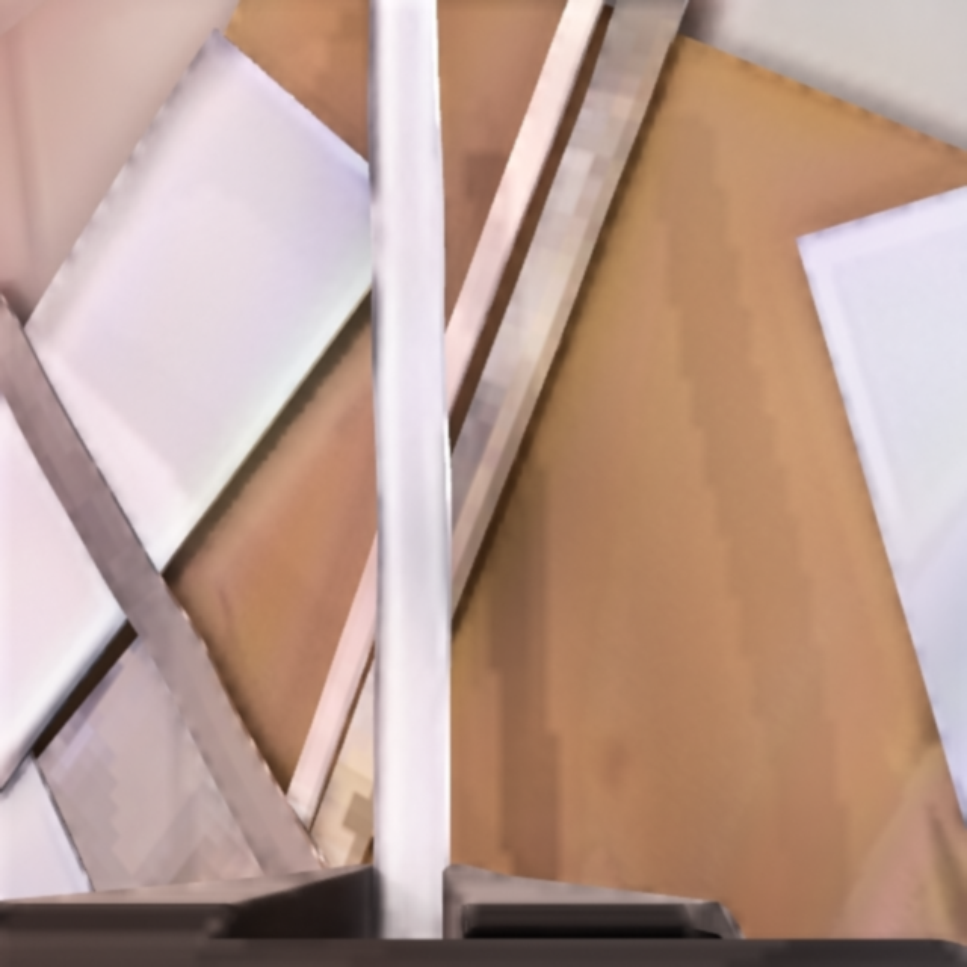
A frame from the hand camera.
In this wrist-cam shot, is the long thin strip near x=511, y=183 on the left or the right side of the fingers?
Right
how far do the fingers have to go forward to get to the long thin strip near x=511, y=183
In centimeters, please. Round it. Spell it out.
Seven centimetres
